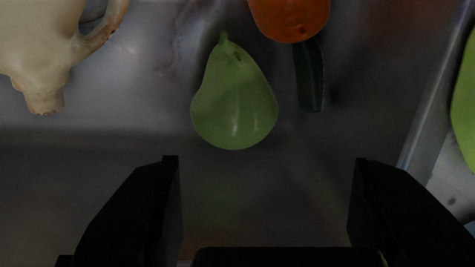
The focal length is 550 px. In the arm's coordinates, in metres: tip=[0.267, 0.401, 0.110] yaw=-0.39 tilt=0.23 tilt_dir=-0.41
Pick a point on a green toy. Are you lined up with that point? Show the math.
Green toy: at (219, 104)
Going straight down, the gripper lands at: (223, 96)
Offset right in the picture ≈ -0.001 m
Offset up in the picture ≈ -0.003 m
Picture right, in the arm's axes = (cos(yaw), sin(yaw)) = (cos(-0.39), sin(-0.39)) = (0.925, -0.380)
Picture up, in the arm's axes = (-sin(yaw), cos(yaw)) = (0.380, 0.925)
Move = offset right * picture right + offset up * picture up = -0.001 * (0.925, -0.380) + (-0.003) * (0.380, 0.925) = (-0.002, -0.002) m
New position = tip + move = (0.267, 0.401) + (-0.002, -0.002) = (0.265, 0.399) m
Distance to move = sqrt((-0.002)^2 + (-0.002)^2) = 0.003 m
Lined up (within 0.02 m)? 0.003 < 0.02, so yes
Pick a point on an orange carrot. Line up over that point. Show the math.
Orange carrot: at (269, 15)
Going straight down, the gripper lands at: (223, 96)
Offset right in the picture ≈ 0.017 m
Offset up in the picture ≈ 0.029 m
Picture right, in the arm's axes = (cos(yaw), sin(yaw)) = (cos(-0.39), sin(-0.39)) = (0.925, -0.380)
Picture up, in the arm's axes = (-sin(yaw), cos(yaw)) = (0.380, 0.925)
Move = offset right * picture right + offset up * picture up = 0.017 * (0.925, -0.380) + 0.029 * (0.380, 0.925) = (0.027, 0.020) m
New position = tip + move = (0.267, 0.401) + (0.027, 0.020) = (0.294, 0.421) m
Distance to move = sqrt(0.027^2 + 0.020^2) = 0.034 m
Lined up before moving (within 0.02 m)? 0.034 >= 0.02, so no
